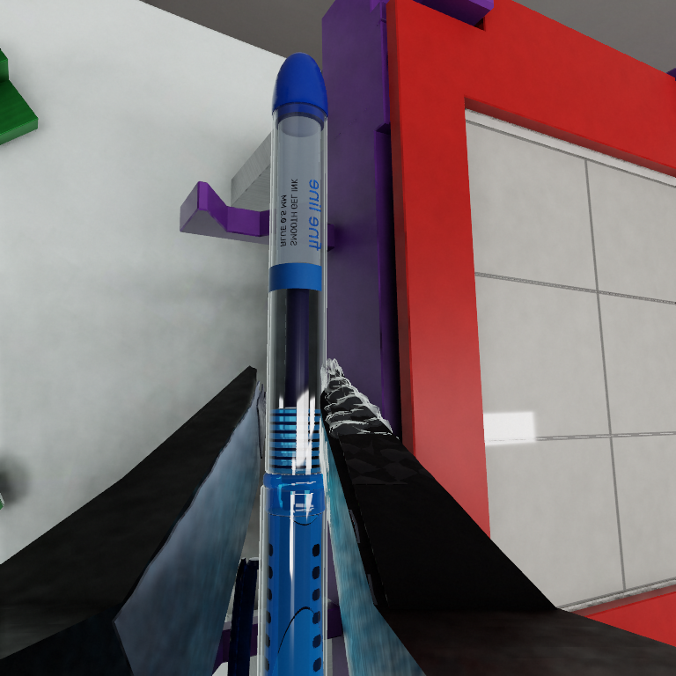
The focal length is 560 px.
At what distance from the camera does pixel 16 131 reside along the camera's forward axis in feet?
0.628

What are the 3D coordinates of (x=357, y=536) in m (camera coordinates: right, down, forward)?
(0.002, 0.022, 0.063)

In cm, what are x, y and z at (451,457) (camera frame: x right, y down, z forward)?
(2.2, 2.3, 10.9)

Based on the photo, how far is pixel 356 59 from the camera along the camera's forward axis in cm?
13.2

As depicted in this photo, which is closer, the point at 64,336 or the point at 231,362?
the point at 64,336

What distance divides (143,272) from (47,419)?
2.43 inches

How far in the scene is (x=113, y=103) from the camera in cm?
21.5

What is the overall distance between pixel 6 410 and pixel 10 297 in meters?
0.038

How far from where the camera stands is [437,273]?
114mm

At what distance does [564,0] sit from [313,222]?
739 mm

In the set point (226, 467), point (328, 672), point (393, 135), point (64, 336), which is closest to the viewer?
point (226, 467)

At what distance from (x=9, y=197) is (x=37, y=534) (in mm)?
114

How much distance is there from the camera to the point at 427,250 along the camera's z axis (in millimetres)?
114

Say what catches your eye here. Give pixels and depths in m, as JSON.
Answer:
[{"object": "blue cylinder", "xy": [287, 566], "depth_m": 0.094}, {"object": "pen", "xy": [287, 265], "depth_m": 0.102}]

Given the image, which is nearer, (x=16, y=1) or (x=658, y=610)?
(x=658, y=610)

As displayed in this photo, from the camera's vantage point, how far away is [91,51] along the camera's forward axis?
0.701 feet

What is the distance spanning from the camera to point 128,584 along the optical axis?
0.056 meters

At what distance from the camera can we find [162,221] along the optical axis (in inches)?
8.56
